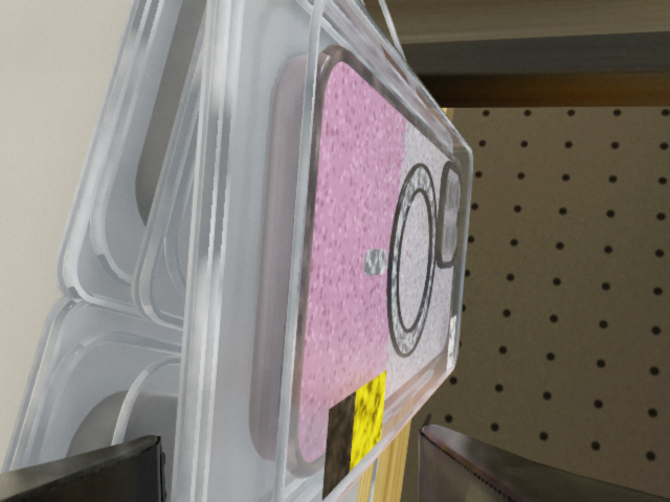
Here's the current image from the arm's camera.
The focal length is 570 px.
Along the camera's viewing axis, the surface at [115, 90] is 9.9 cm out.
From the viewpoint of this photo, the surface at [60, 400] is 9.2 cm away.
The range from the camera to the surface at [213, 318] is 8.2 cm.
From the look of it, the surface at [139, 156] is 10.8 cm from the camera.
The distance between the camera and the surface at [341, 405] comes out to 10.5 cm.
